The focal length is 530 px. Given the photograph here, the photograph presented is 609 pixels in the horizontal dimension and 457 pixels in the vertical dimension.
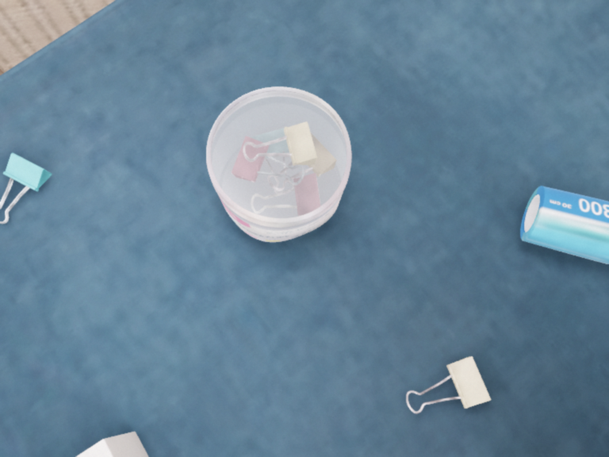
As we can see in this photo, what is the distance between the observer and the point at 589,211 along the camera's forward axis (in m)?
0.37

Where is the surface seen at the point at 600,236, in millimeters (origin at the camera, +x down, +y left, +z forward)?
(6, -206, 367)

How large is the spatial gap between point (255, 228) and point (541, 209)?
202 mm

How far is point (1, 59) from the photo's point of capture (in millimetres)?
949

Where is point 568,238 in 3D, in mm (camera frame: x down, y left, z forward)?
(7, -186, 372)

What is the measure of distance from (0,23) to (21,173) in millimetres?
604

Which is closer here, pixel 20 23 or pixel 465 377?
pixel 465 377

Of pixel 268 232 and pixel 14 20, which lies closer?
pixel 268 232

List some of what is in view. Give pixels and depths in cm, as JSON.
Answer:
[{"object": "cream binder clip", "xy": [470, 390], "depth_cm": 36.7}, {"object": "turquoise binder clip", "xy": [15, 166], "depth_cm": 41.9}, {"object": "blue cylinder", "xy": [561, 216], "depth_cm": 36.9}]

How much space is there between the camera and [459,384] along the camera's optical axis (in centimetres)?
37.0

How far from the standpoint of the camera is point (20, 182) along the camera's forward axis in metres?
0.42

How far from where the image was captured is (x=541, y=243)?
1.256ft

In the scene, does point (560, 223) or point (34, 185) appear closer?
point (560, 223)

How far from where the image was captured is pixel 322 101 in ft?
1.22

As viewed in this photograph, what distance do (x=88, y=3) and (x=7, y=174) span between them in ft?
1.86

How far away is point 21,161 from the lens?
417 millimetres

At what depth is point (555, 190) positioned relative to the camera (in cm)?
38.0

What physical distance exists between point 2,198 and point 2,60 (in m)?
0.68
